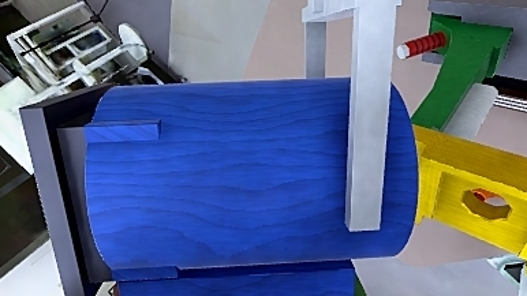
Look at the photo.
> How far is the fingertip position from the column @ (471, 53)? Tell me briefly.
Distance from the fingertips to the column @ (471, 53): 10.7 inches.
